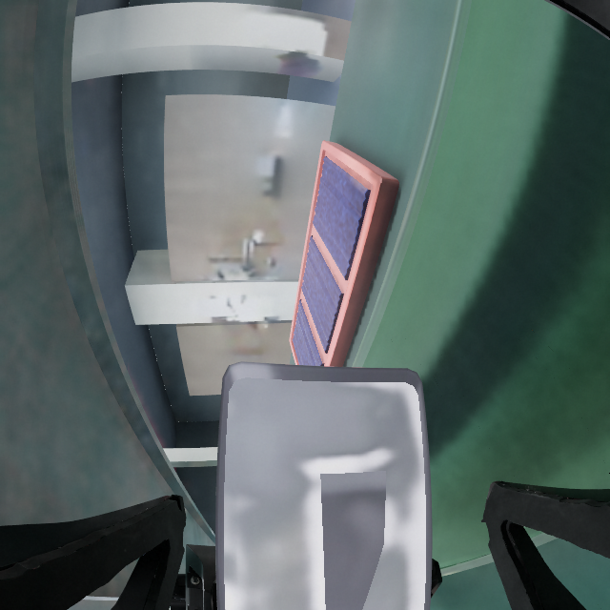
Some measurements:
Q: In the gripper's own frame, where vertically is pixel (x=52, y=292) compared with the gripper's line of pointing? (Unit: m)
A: 0.07 metres up.
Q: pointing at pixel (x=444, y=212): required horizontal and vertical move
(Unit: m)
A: 0.15 metres right, 0.16 metres up.
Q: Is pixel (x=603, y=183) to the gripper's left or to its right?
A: Right.
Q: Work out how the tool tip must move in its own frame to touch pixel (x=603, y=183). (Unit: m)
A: 0.20 metres right, 0.14 metres up, 0.07 metres forward.
